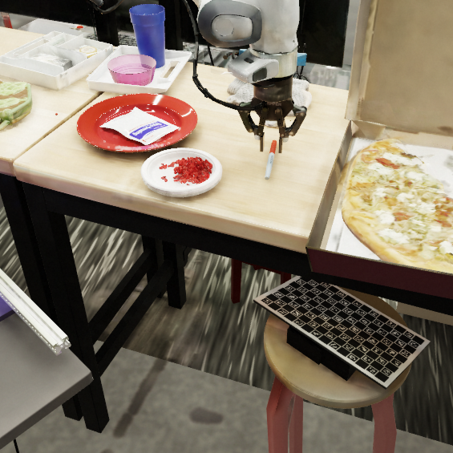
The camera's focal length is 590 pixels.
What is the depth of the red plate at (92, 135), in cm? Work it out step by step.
Actual size ~ 25.8 cm
Edges: (76, 122), (197, 122)
Size in the image = 197 - 76 = 121 px
Distance = focal length * actual size / size in the image = 590 * 25.8 / 121 = 125.8 cm
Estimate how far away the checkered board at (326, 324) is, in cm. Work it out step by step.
Actual size ~ 32.1 cm
Edges: (269, 290), (403, 370)
Size in the image = sqrt((403 - 269)**2 + (370 - 290)**2) = 156 px
Distance = focal length * actual size / size in the image = 590 * 32.1 / 156 = 121.4 cm
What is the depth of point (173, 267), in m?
2.023
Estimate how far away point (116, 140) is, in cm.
127.5
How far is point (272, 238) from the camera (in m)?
1.076
